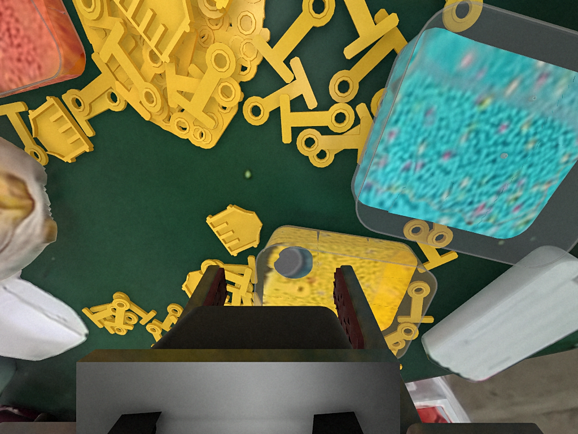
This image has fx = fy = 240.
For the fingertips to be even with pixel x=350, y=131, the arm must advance four inches.
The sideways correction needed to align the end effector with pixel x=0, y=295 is fifteen inches left.
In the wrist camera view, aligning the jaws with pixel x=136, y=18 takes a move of four inches left and five inches up.
